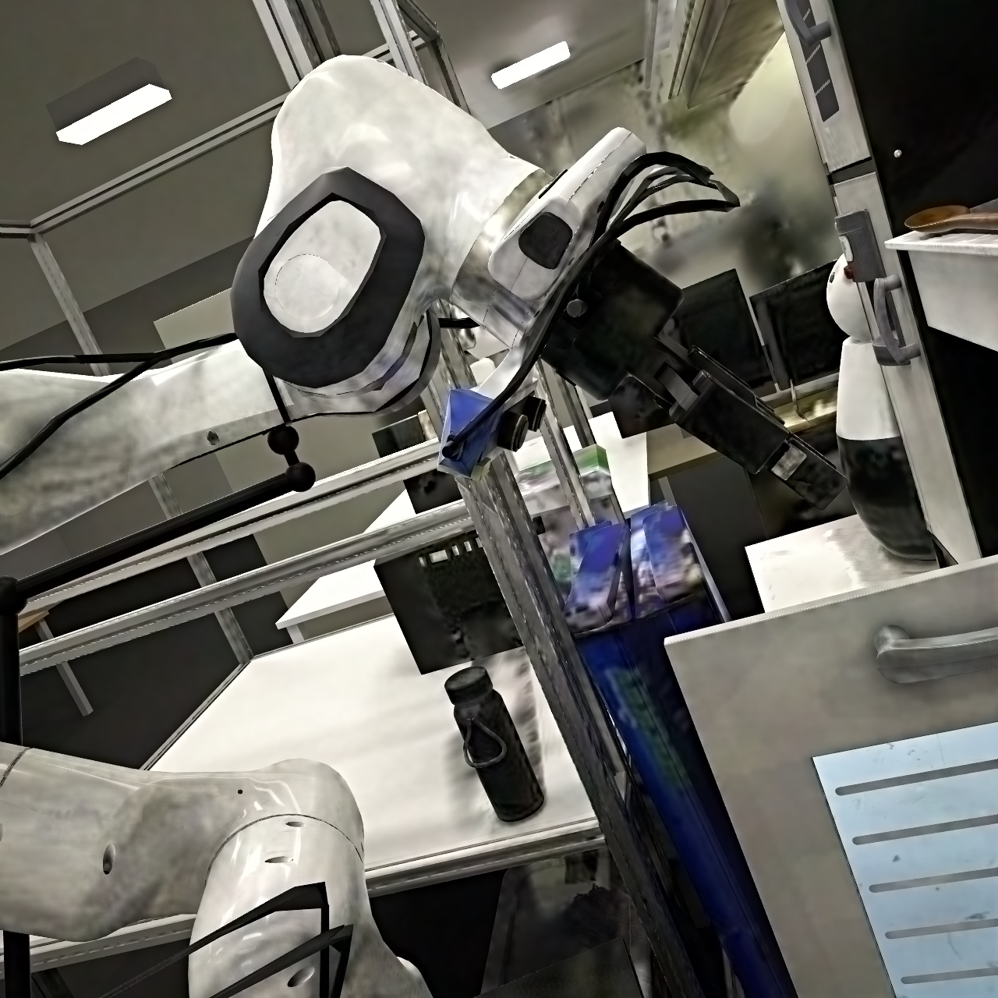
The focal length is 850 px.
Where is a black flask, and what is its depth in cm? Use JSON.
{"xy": [493, 763], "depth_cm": 128.0}
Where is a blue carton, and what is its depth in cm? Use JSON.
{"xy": [690, 602], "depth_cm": 121.7}
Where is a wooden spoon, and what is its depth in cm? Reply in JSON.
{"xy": [940, 217], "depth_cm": 77.4}
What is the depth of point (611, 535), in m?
1.478
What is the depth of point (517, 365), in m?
0.464
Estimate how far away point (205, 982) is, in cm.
48.3
